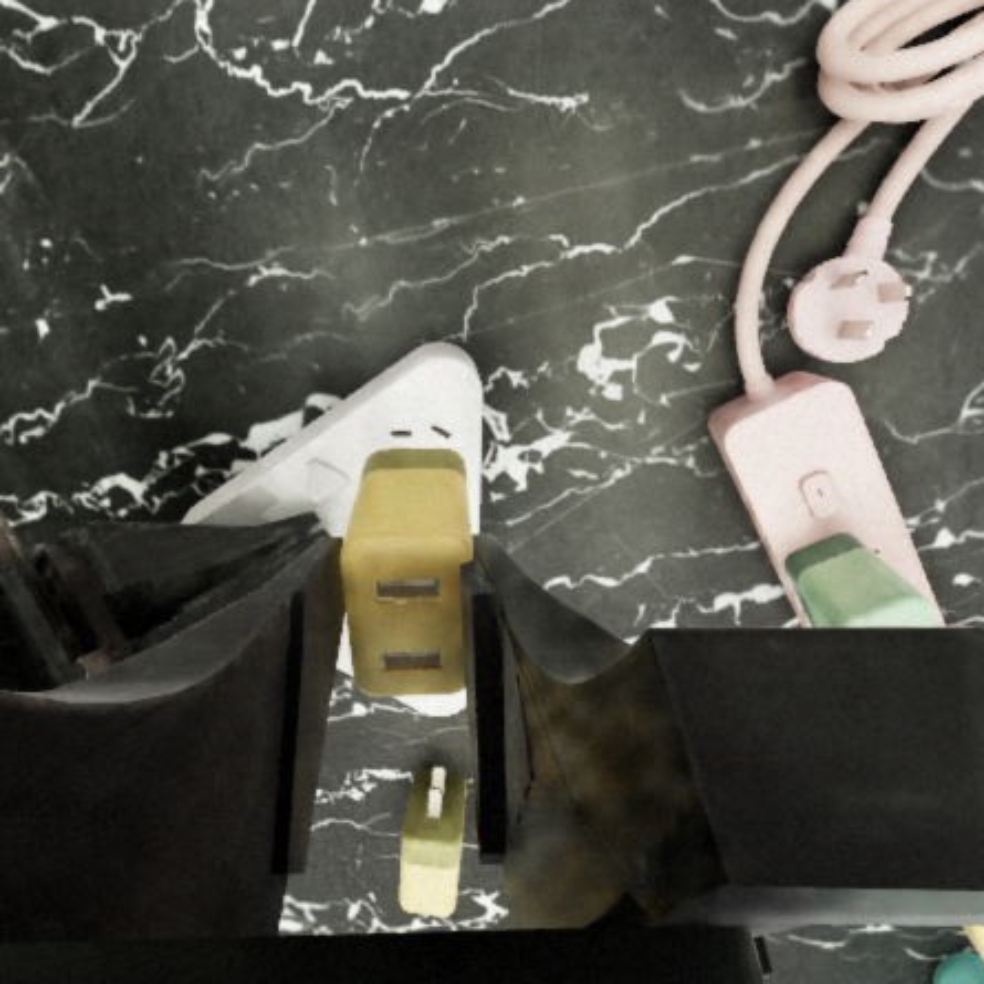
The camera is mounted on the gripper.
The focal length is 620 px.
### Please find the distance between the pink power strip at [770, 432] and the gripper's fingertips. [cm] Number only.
14

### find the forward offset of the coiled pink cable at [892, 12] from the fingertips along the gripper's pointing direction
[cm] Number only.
14

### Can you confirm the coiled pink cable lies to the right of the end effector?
Yes.

